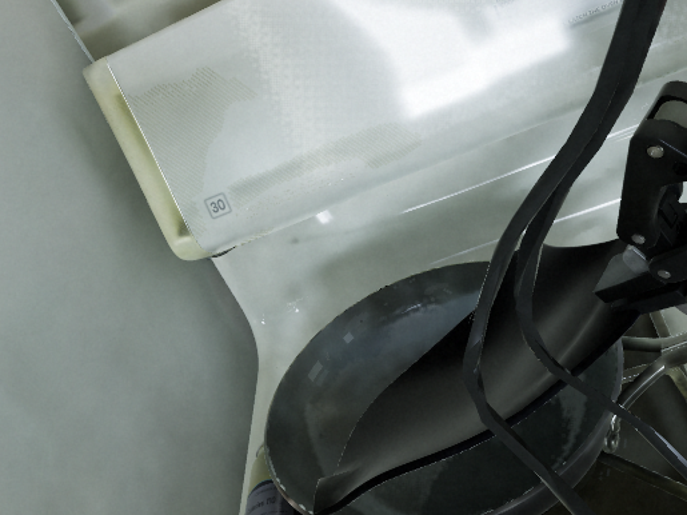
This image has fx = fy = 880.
1. Measured from the camera, is the black curved sheet at (412, 427) farther than the surface at (206, 36)? Reply YES or NO.
NO
2. How far is the surface at (254, 66) away from the black curved sheet at (412, 427), in mm?
271 mm
3. The surface at (232, 167) and the surface at (556, 436): which of them is farther from the lens?
the surface at (232, 167)
4. Give the depth of the surface at (270, 50) relative to the camera. (in mm)
579 mm
